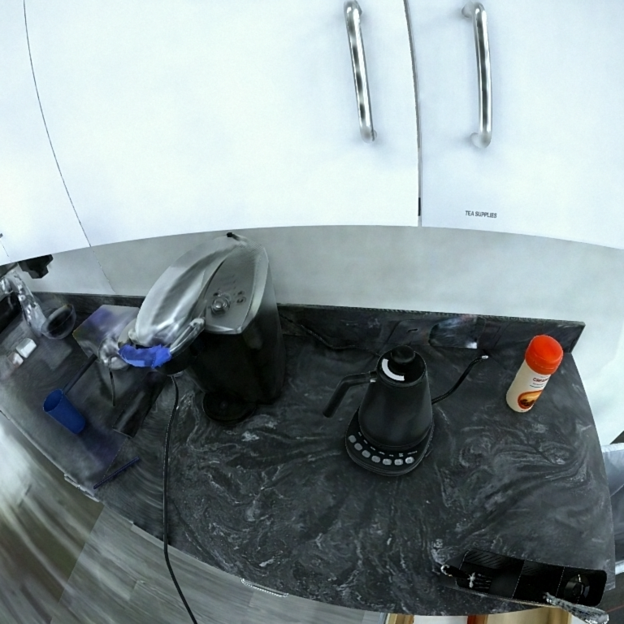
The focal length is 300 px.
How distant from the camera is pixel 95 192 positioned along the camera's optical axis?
30.5 cm

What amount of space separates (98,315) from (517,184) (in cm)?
109.8

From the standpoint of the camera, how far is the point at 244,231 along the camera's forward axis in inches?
26.52

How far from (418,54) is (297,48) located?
0.295ft

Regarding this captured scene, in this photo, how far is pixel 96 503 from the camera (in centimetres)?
119.9

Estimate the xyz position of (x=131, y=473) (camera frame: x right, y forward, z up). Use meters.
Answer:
(-0.411, 0.539, -0.366)

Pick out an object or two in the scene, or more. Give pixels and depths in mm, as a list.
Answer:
- power cord [166, 516]: 446 mm
- black kettle [392, 425]: 465 mm
- dark bowl [61, 317]: 1063 mm

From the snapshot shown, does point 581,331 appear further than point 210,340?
Yes

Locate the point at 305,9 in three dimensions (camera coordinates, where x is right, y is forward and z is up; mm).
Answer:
(-5, 146, 224)

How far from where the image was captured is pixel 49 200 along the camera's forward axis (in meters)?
0.33

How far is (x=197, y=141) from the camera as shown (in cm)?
24.0

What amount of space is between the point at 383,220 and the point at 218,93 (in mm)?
184

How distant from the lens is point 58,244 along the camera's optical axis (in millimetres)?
396

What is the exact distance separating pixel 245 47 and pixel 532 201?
26.5 centimetres

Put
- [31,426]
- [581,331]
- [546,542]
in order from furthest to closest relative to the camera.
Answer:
1. [31,426]
2. [581,331]
3. [546,542]

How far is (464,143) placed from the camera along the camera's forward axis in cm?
18.7

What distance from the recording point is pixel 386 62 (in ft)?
0.54

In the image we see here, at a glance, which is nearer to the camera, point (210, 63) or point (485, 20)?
point (485, 20)
